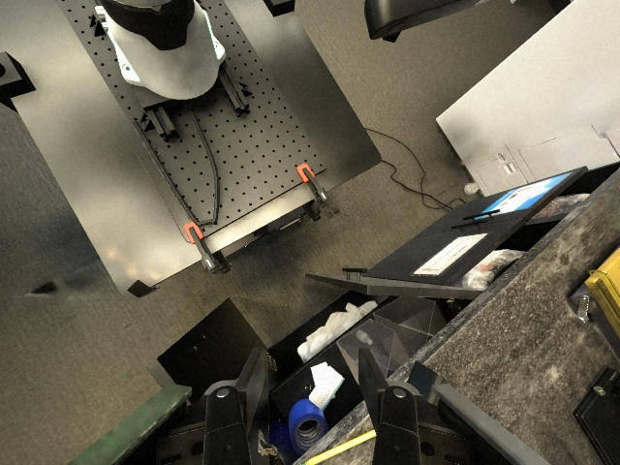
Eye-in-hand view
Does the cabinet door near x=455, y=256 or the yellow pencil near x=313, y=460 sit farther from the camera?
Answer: The cabinet door.
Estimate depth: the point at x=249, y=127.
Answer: 46.6 cm.
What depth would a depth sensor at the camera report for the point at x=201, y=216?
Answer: 42.1 cm.
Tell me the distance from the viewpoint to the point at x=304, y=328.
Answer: 107.5 cm.
